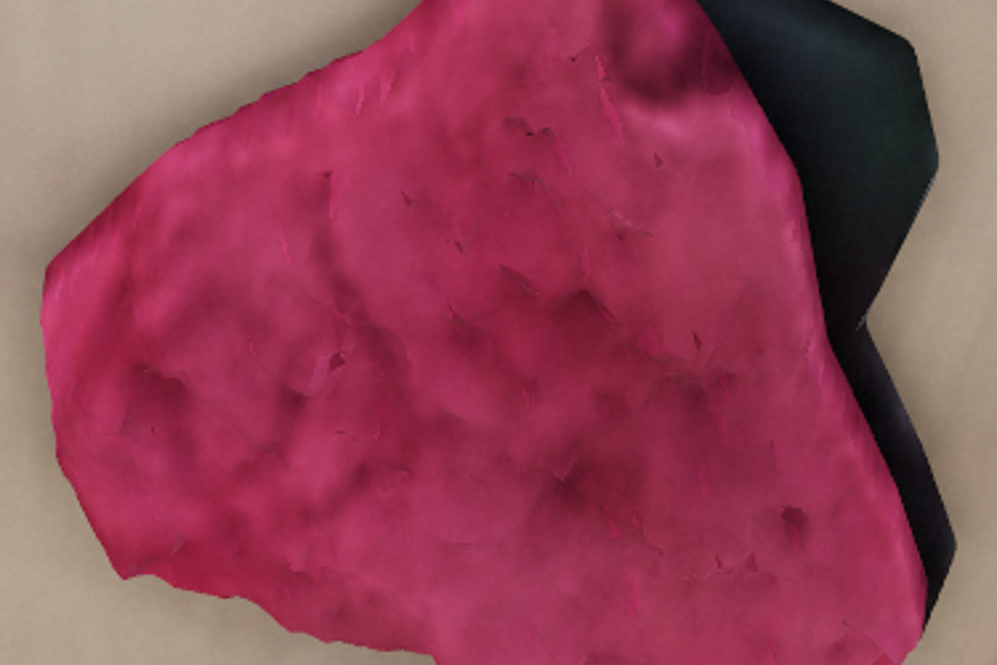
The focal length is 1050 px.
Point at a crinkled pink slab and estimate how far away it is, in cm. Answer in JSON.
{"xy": [376, 320], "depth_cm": 17.8}
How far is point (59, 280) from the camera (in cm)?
18.9
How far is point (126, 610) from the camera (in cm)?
23.1
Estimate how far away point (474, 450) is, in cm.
18.6
